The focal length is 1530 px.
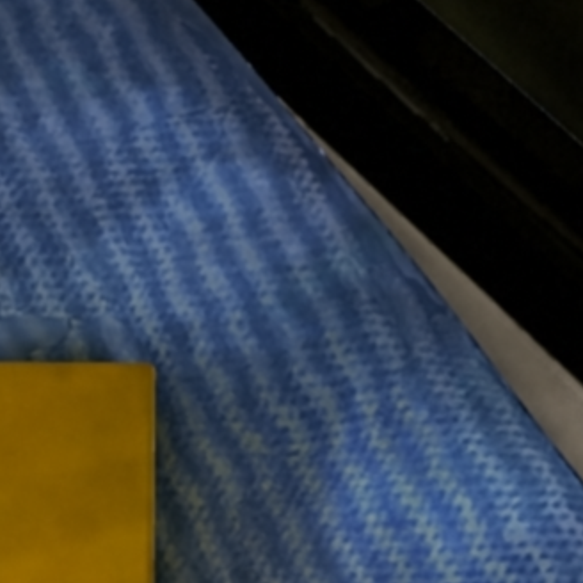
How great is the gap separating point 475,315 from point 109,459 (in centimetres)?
7.0

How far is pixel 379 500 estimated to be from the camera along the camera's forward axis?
0.769ft

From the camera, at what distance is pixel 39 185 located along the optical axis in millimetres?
233

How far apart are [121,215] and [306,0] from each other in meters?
0.052

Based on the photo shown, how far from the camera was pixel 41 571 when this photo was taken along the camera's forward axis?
0.658ft

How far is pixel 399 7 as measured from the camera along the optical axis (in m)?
0.258

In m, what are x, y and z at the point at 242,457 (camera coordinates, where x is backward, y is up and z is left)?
(-0.233, -0.025, 0.008)

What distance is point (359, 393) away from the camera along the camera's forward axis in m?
0.237

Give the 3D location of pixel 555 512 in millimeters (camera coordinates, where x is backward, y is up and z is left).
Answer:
(-237, -34, -40)

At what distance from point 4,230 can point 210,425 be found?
43 mm

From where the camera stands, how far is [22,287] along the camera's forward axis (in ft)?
0.755

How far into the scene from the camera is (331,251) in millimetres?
241

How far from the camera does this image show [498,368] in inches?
9.60

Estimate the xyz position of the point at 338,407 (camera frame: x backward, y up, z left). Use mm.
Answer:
(-237, -18, -7)

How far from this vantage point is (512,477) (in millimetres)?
238

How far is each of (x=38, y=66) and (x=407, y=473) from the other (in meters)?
0.085
